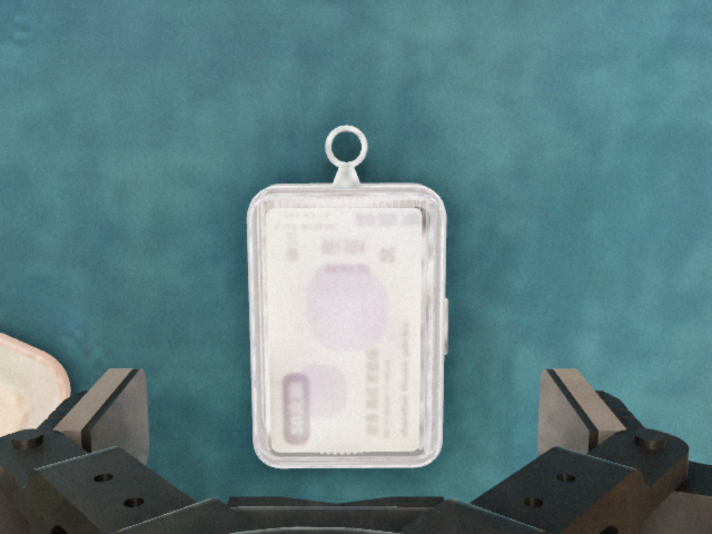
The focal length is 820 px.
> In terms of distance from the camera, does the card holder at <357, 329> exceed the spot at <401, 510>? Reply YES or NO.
YES
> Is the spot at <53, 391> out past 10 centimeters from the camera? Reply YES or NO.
YES
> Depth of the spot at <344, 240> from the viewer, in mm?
241 millimeters
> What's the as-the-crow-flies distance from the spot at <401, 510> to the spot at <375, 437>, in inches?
5.5 inches
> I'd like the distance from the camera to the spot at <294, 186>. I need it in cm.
24.7 centimeters
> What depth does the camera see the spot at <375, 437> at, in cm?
25.3 centimeters
